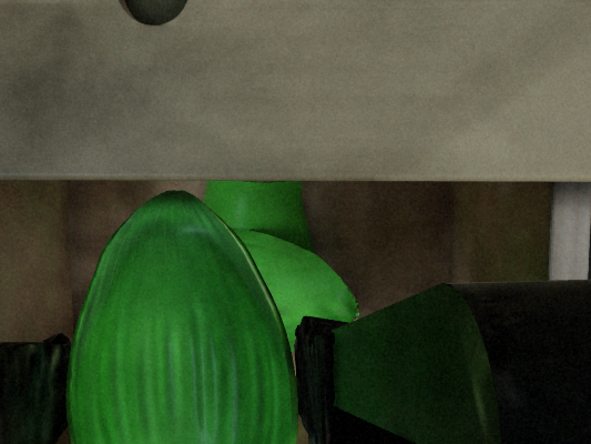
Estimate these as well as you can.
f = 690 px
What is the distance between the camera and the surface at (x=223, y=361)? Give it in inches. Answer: The depth is 4.3 inches.
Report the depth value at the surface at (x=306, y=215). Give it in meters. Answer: Close to 0.182 meters.
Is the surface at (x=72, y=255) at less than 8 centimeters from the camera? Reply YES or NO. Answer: NO
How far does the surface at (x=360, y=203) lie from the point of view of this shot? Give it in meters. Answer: Close to 0.181 meters.
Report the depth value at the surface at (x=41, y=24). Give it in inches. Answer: About 3.3 inches from the camera.
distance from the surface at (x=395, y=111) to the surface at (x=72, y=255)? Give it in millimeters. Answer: It's about 128 millimeters.
